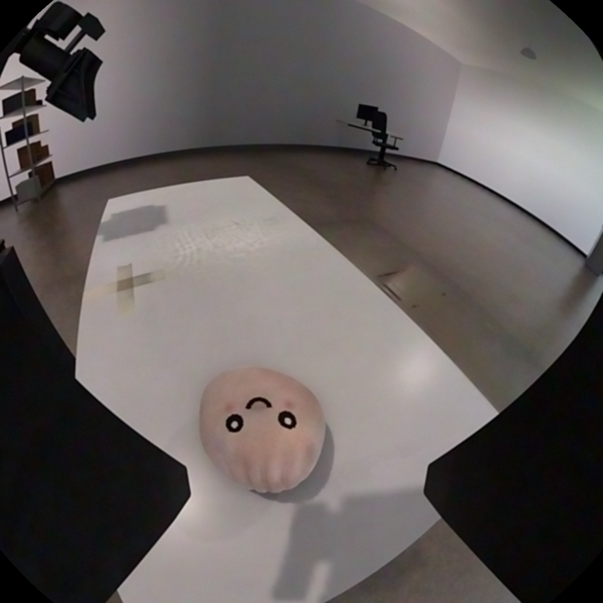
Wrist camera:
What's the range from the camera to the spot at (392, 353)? 282mm
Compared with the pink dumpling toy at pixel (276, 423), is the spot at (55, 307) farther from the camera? yep
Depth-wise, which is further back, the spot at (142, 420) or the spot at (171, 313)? the spot at (171, 313)
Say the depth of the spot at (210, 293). 319mm
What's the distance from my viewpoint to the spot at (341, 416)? 221mm
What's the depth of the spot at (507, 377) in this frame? 1180mm
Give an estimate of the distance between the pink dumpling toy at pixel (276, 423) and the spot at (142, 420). 136mm
